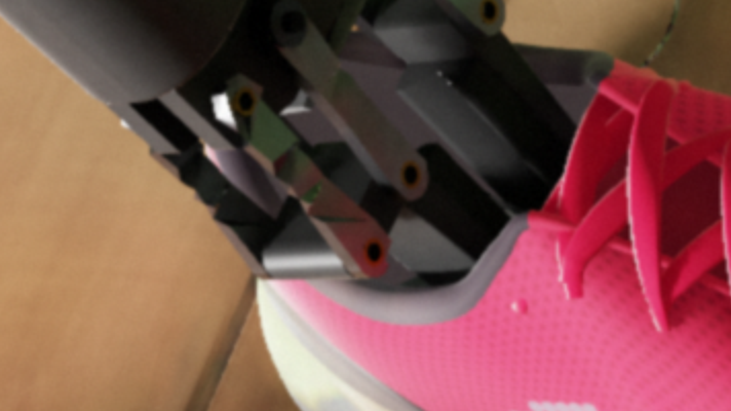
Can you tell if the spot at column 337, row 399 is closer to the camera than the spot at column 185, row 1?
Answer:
No.
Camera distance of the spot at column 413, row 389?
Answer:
0.754 meters.
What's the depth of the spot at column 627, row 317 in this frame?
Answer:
0.681 meters.
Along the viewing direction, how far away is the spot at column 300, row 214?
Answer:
0.702 meters.
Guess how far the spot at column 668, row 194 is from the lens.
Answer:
0.695 meters.
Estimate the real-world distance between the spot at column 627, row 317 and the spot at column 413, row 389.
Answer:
0.087 meters.
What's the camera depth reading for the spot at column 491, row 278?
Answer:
0.697 meters.
